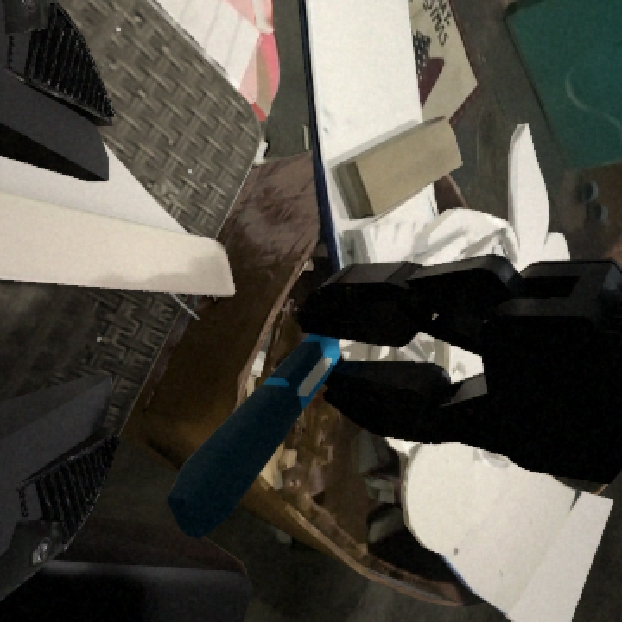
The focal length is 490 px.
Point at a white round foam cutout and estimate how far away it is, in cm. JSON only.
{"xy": [436, 489], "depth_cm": 53.4}
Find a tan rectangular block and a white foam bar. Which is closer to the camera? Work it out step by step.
Tan rectangular block: at (422, 158), depth ≈ 48.0 cm
White foam bar: at (149, 253), depth ≈ 30.1 cm
Compare the depths: 30.1 < 48.0
Answer: white foam bar
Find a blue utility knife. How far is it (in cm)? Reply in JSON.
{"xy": [235, 439], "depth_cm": 21.8}
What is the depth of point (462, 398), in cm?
24.6
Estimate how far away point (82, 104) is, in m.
0.140
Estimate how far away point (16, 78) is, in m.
0.113
